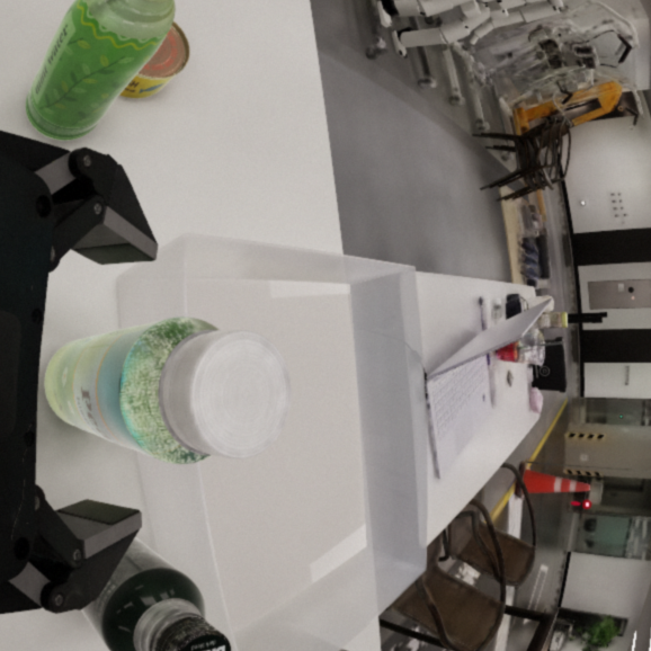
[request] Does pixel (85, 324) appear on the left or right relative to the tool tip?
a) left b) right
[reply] a)
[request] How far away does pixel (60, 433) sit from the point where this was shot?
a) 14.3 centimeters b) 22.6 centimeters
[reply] b)
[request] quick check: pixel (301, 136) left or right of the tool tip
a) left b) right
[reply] b)
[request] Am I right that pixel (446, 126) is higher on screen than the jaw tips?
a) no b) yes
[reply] b)
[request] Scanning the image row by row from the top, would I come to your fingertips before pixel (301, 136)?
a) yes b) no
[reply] b)
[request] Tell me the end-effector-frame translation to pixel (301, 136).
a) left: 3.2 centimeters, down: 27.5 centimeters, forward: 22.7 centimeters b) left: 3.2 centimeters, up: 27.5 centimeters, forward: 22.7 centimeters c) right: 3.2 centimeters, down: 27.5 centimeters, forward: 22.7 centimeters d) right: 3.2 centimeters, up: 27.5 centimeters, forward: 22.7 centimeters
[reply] d)
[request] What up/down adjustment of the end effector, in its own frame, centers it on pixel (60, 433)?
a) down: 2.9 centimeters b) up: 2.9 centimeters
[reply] a)
